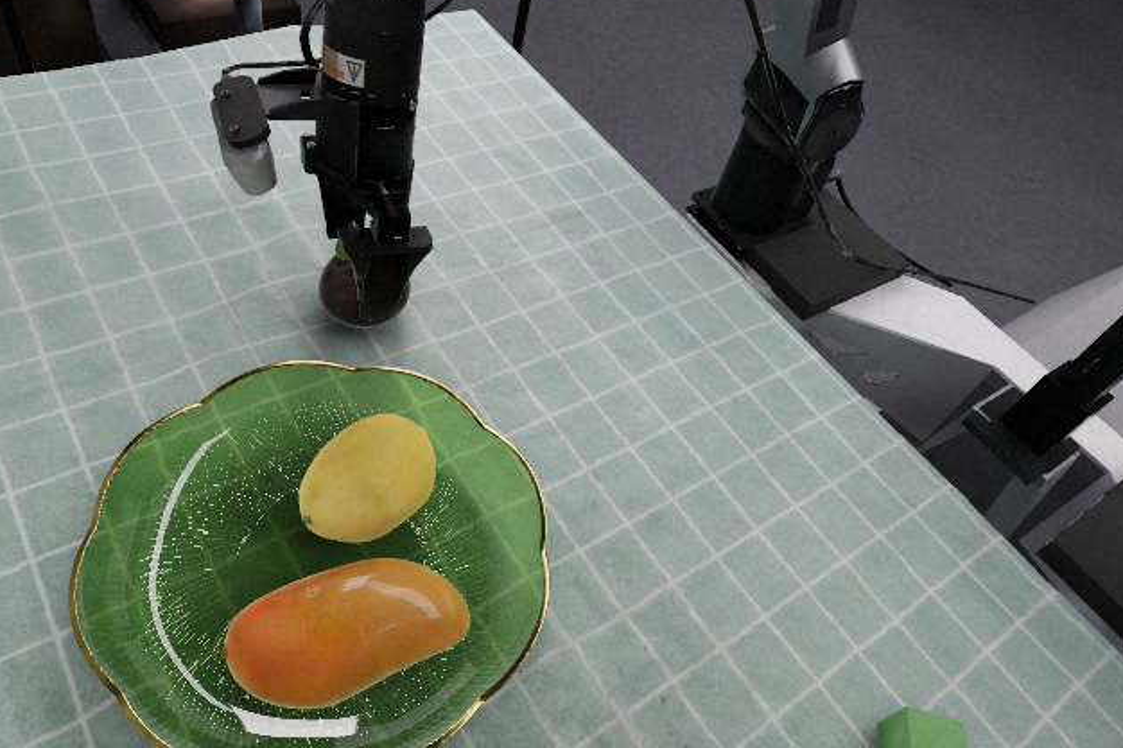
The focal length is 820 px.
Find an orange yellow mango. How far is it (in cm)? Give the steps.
Location: (295, 623)
Edges: (313, 574), (369, 686)
Apparent size = sqrt((369 - 313)^2 + (686 - 574)^2) = 125 px
Real size: about 6.2 cm
Distance from the camera = focal length * real size / apparent size = 820 * 6.2 / 125 = 40.7 cm
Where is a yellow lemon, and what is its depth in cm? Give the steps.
Location: (345, 481)
Edges: (309, 528), (425, 432)
Apparent size = sqrt((425 - 309)^2 + (528 - 432)^2) = 151 px
Real size: about 8.3 cm
Distance from the camera = focal length * real size / apparent size = 820 * 8.3 / 151 = 45.1 cm
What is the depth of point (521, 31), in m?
1.482
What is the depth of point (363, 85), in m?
0.462
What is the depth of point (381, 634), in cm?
40.2
